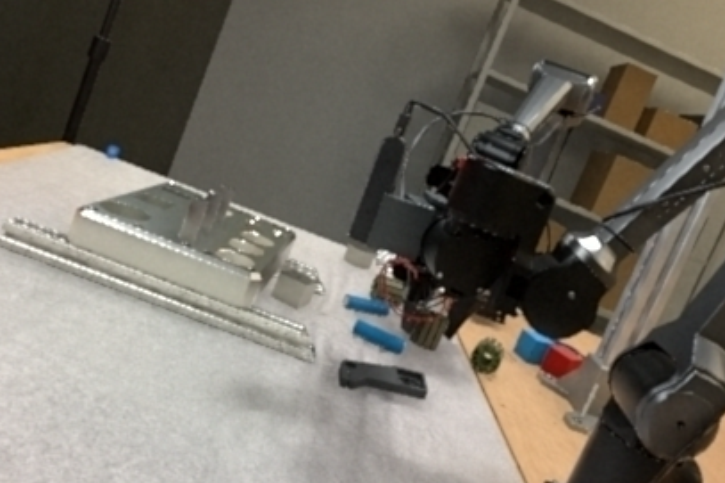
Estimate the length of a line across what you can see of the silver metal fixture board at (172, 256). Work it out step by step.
Physical size: about 11.5 cm
Endpoints: (155, 303), (196, 192)
Size in the image = sqrt((196 - 155)^2 + (303 - 192)^2) = 118 px
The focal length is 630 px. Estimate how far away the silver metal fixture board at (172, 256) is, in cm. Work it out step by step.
Distance from the camera = focal length * physical size / size in the image = 630 * 11.5 / 118 = 61.4 cm
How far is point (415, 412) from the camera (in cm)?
61.9
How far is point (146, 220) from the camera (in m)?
0.666
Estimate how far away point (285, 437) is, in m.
0.484
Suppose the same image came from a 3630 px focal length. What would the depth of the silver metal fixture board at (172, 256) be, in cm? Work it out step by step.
Distance from the camera = focal length * physical size / size in the image = 3630 * 11.5 / 118 = 353.8 cm
